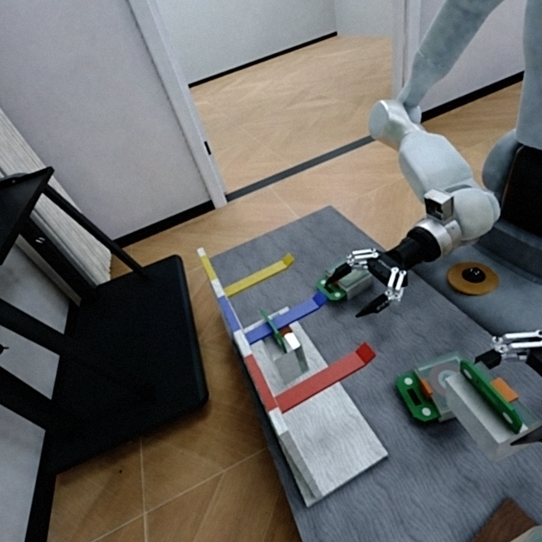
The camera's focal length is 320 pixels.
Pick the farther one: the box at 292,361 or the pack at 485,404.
the box
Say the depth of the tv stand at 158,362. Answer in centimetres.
93.7 cm
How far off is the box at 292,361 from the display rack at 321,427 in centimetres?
13.6 cm
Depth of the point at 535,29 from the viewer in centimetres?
45.6 cm
